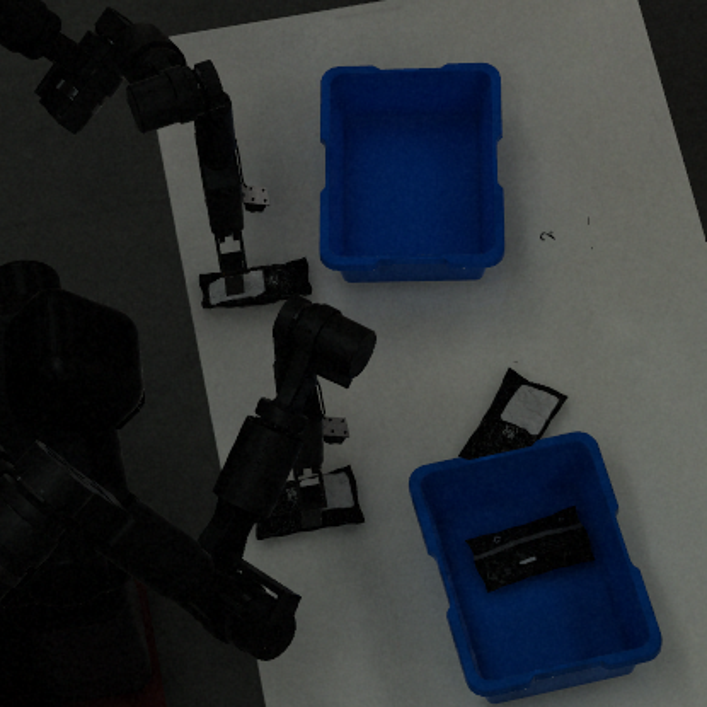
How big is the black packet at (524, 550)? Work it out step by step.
Physical span ≈ 14.0 cm
Opposite edges: (475, 567), (587, 531)
Span in the image = √((587 - 475)² + (567 - 531)²) = 118 px
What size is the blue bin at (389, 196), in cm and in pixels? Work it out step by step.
Physical span ≈ 21.5 cm
Opposite edges: (325, 172), (497, 172)
Span in the image = 497 - 325 = 172 px
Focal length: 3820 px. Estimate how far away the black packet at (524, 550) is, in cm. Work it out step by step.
Depth = focal length × physical span / span in the image = 3820 × 14.0 / 118 = 453.2 cm
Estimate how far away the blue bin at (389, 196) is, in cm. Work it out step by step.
Depth = focal length × physical span / span in the image = 3820 × 21.5 / 172 = 477.5 cm
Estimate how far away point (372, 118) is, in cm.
492.0
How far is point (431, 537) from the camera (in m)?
4.48
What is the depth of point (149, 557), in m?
4.12
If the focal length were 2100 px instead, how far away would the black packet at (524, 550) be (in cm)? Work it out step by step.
Depth = focal length × physical span / span in the image = 2100 × 14.0 / 118 = 249.2 cm
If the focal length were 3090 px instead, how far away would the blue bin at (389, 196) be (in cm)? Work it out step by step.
Depth = focal length × physical span / span in the image = 3090 × 21.5 / 172 = 386.2 cm
